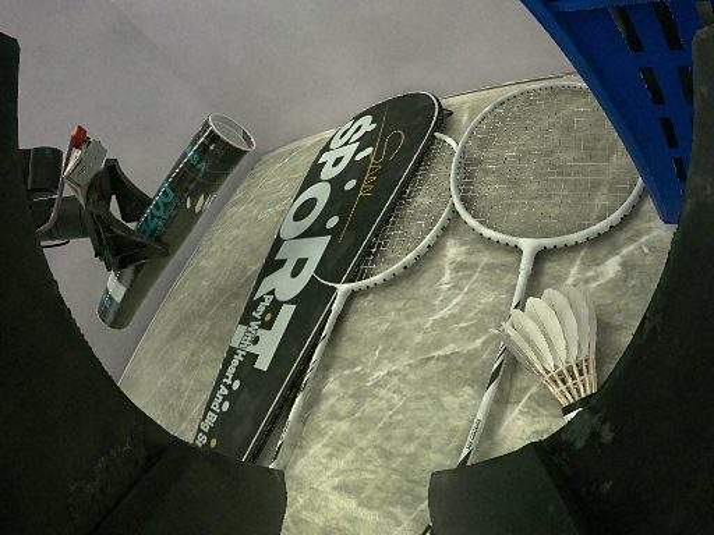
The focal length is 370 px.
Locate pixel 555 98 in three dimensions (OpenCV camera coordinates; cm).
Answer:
(23.8, -20.3, 36.2)

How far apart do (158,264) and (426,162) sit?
37.6 centimetres

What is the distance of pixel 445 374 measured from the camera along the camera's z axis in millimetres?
261

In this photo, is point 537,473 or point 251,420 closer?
point 537,473

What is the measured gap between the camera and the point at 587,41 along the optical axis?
0.117 metres

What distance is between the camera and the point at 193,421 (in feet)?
1.326

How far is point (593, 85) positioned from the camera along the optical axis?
0.444ft

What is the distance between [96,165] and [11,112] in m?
0.401

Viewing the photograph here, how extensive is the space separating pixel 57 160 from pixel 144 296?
0.791ft

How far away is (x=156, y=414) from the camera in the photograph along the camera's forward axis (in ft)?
1.526

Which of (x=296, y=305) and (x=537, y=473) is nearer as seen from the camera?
(x=537, y=473)

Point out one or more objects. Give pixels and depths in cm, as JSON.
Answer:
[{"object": "black shuttlecock tube", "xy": [161, 218], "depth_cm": 40.7}, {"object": "badminton racket", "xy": [533, 247], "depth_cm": 25.9}, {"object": "black racket bag", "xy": [248, 411], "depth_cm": 33.5}]

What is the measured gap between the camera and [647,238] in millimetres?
215

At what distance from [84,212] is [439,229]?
1.305 feet

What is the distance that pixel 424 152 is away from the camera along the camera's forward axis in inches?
16.80

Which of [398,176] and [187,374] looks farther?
[187,374]

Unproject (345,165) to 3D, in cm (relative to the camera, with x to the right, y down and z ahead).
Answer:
(-1.7, -14.9, 51.8)

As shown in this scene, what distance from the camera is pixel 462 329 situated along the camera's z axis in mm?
275
